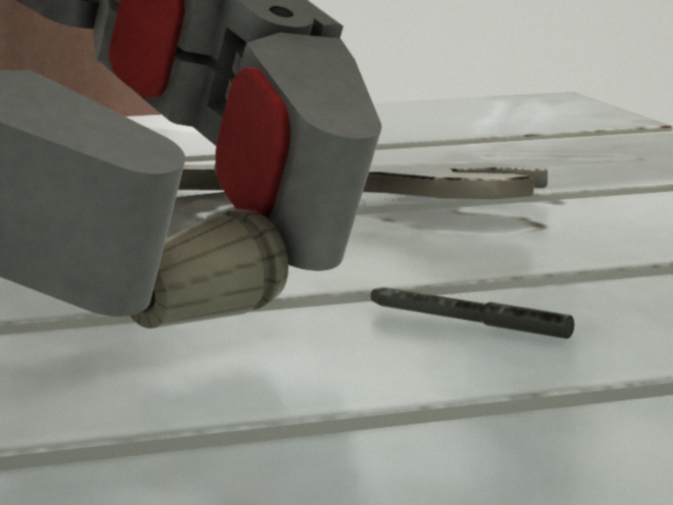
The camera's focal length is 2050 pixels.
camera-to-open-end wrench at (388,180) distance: 58 cm
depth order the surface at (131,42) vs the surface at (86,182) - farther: The surface at (131,42)
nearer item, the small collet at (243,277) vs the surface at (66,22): The small collet at (243,277)
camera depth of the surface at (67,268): 42 cm
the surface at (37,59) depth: 115 cm
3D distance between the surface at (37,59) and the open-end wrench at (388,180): 60 cm
